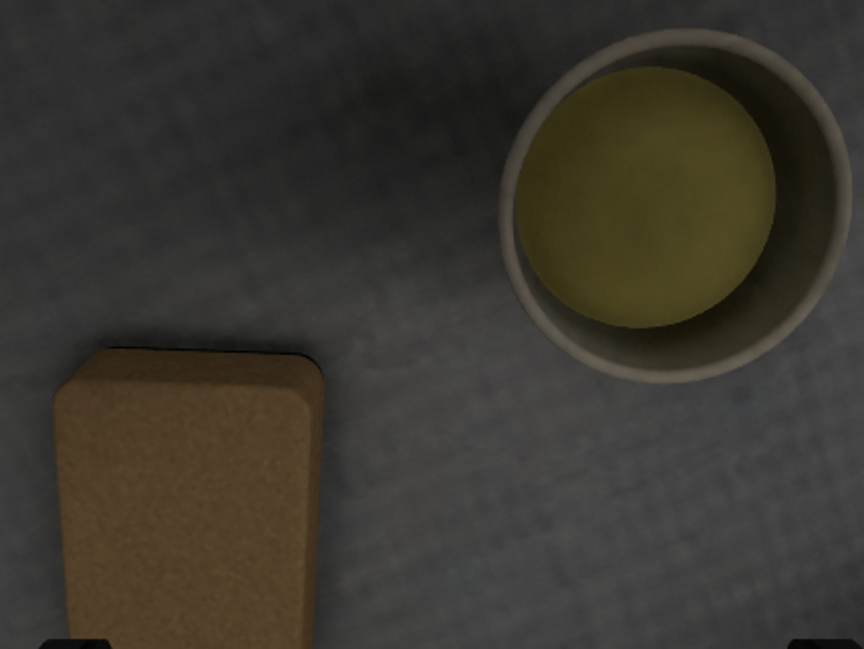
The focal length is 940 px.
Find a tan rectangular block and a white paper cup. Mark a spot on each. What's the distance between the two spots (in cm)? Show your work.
Tan rectangular block: pixel (216, 613), depth ≈ 27.0 cm
White paper cup: pixel (740, 67), depth ≈ 19.3 cm
Gap in the image plane ≈ 18.3 cm
Depth gap = 27.0 - 19.3 = 7.7 cm
Total distance = sqrt(gap in the image plane^2 + depth gap^2) = sqrt(18.3^2 + 7.7^2) = 19.9 cm
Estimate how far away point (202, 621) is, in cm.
27.1
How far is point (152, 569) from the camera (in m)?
0.266
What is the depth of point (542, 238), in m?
0.209
